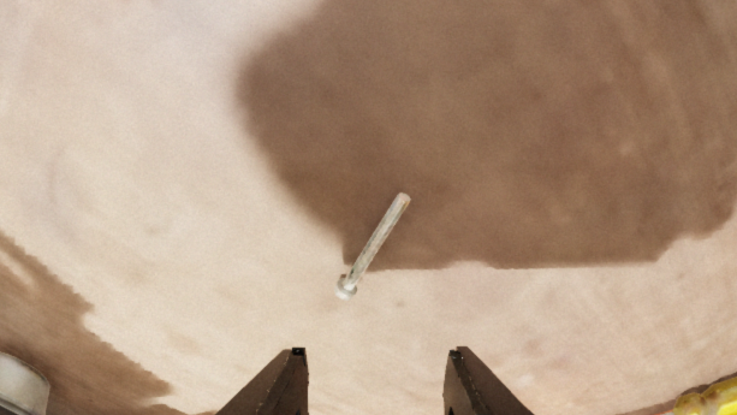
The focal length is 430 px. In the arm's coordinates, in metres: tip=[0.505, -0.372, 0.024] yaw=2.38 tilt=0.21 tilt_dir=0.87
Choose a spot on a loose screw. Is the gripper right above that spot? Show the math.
Loose screw: at (346, 294)
Spot straight below the gripper: (375, 265)
Gap right in the picture ~ -0.009 m
Gap up in the picture ~ -0.004 m
Picture right, in the arm's axes = (cos(yaw), sin(yaw)) = (cos(2.38), sin(2.38)) = (-0.724, 0.690)
Picture up, in the arm's axes = (-sin(yaw), cos(yaw)) = (-0.690, -0.724)
Move = gap right * picture right + gap up * picture up = -0.009 * (-0.724, 0.690) + (-0.004) * (-0.690, -0.724) = (0.009, -0.003) m
Goal = tip + move = (0.505, -0.372) + (0.009, -0.003) = (0.514, -0.375) m
Distance to move = sqrt(0.009**2 + (-0.003)**2) = 0.009 m
Lined up (within 0.02 m)? 0.009 < 0.02, so yes
